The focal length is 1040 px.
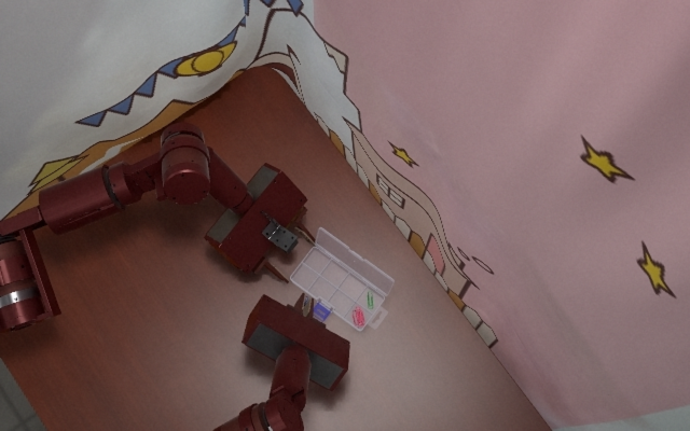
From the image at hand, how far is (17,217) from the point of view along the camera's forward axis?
4.476ft

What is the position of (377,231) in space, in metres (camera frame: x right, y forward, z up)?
(0.051, 1.604, -0.024)

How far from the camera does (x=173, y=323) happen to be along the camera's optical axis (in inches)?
61.67

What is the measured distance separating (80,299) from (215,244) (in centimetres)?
26.2

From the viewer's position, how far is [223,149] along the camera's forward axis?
5.367ft

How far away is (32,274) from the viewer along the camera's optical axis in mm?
1380

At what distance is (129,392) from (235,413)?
0.16 meters

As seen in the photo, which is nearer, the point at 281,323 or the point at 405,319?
the point at 281,323

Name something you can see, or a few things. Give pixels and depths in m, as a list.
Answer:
- clear plastic sorting box [330,275]: 1.584 m

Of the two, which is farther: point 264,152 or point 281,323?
point 264,152

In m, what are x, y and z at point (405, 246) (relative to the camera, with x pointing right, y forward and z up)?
(0.094, 1.598, -0.047)

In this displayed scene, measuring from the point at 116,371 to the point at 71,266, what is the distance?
0.18 m

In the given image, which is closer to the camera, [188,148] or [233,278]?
[188,148]

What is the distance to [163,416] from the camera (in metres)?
1.53

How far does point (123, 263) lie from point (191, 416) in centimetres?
25.6

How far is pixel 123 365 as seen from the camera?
5.086ft

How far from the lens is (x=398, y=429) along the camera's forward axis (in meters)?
1.53

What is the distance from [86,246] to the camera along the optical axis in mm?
1596
